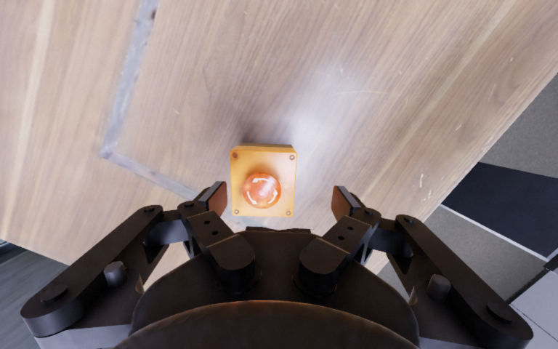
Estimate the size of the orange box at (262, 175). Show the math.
True span ≈ 8.9 cm
Opposite edges: (261, 216), (263, 143)
Span in the image = √((263 − 261)² + (216 − 143)²) = 73 px
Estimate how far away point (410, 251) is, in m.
0.095
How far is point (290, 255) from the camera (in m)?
0.071
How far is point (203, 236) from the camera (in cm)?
7.0
